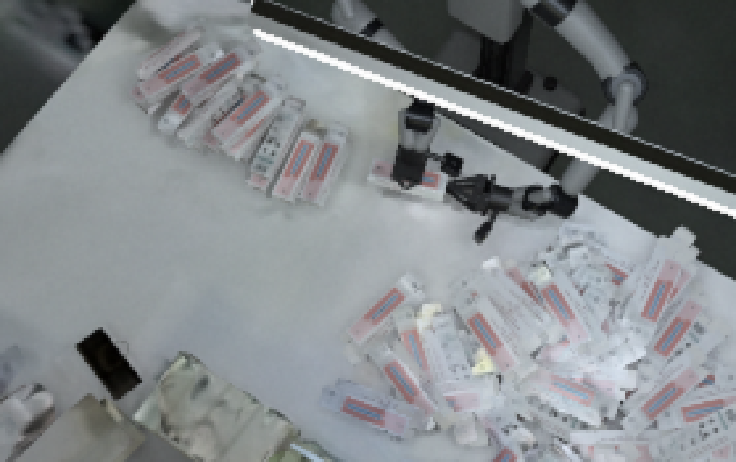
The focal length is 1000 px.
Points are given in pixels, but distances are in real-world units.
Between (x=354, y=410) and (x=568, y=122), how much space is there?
3.763 ft

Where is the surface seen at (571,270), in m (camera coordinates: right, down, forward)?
(0.458, 0.089, 2.238)

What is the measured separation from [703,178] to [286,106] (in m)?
1.362

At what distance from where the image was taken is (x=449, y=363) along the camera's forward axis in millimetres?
2204

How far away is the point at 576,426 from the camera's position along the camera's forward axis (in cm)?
213.6

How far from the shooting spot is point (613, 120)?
2.028 metres

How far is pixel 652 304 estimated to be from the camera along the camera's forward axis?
2.176 meters

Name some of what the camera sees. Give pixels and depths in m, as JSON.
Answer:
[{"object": "heaped flat carton", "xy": [708, 431], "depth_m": 2.116}]

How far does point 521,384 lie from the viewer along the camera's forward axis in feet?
7.092

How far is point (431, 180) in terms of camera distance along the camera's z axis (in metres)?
2.213

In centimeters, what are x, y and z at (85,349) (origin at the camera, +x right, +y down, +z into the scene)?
(-63.6, 26.9, 228.6)

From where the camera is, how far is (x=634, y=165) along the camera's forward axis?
120.7 centimetres

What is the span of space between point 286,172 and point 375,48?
3.720 ft

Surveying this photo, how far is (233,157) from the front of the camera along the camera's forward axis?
92.88 inches

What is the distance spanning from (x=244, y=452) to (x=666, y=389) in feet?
3.006
